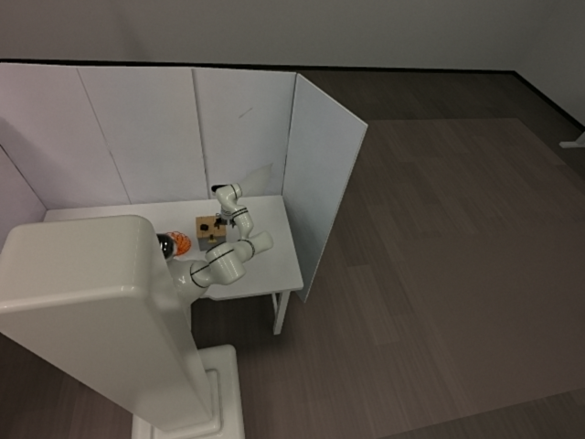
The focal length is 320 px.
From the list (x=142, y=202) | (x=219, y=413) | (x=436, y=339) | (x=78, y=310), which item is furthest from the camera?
(x=436, y=339)

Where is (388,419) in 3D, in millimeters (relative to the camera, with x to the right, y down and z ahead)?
(557, 1154, 1847)

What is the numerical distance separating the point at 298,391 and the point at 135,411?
110.2 centimetres

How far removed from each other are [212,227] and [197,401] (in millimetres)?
710

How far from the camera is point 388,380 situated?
6.493ft

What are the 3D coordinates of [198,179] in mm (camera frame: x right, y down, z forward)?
(-483, -205, 1647)

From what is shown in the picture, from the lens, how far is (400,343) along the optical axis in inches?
84.21

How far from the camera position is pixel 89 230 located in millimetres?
516

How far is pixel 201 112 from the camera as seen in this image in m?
1.37

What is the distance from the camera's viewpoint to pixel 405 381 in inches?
78.26

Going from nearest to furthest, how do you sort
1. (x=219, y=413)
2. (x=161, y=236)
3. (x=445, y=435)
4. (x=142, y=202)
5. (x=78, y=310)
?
1. (x=78, y=310)
2. (x=161, y=236)
3. (x=219, y=413)
4. (x=142, y=202)
5. (x=445, y=435)

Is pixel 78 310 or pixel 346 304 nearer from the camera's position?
pixel 78 310

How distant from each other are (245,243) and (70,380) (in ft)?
5.12

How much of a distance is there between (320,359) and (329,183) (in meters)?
1.20

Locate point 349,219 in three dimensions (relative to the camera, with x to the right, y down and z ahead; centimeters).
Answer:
(49.8, -0.4, 278.7)

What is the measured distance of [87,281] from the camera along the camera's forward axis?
1.515 ft

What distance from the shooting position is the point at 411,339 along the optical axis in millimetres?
2164

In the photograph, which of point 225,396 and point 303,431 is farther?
point 303,431

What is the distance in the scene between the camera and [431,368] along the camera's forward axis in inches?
81.10

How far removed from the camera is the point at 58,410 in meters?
1.69

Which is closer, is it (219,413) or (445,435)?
(219,413)

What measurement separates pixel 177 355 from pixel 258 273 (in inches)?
31.57

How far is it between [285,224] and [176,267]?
2.777 ft
